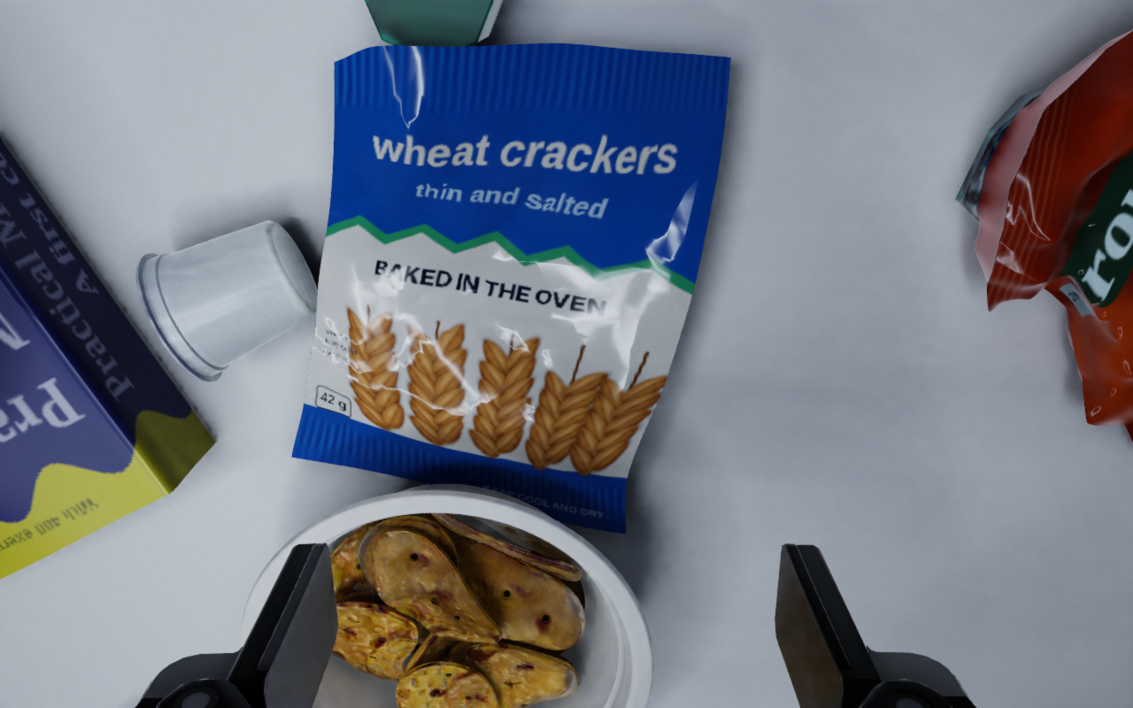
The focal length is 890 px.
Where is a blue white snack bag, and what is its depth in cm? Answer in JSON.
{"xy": [571, 222], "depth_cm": 30.3}
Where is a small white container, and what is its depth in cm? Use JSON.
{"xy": [233, 309], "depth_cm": 29.9}
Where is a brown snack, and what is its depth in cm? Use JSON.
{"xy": [395, 566], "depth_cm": 34.3}
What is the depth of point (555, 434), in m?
0.329
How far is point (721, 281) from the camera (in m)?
0.337
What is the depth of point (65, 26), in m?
0.306
